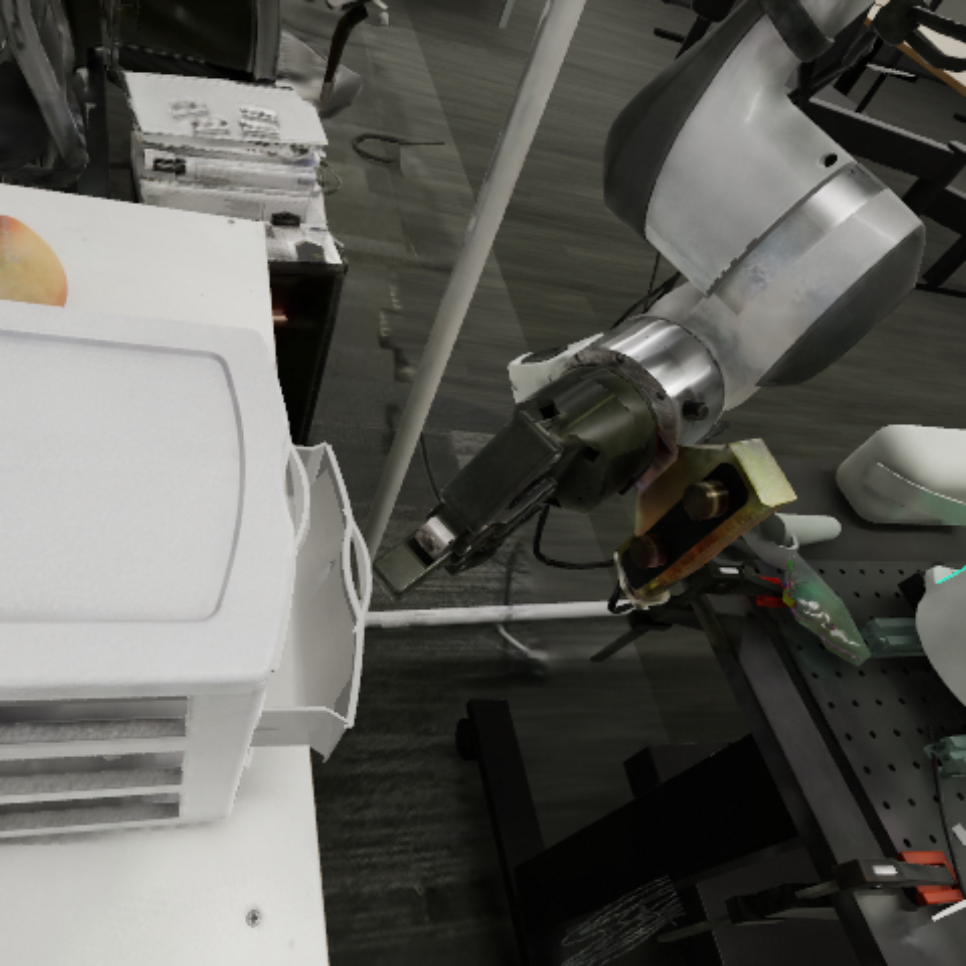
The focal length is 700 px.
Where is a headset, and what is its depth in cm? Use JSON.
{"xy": [930, 471], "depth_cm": 68.1}
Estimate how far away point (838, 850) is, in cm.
49.7
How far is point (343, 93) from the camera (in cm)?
182.8
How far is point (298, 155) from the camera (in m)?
1.297
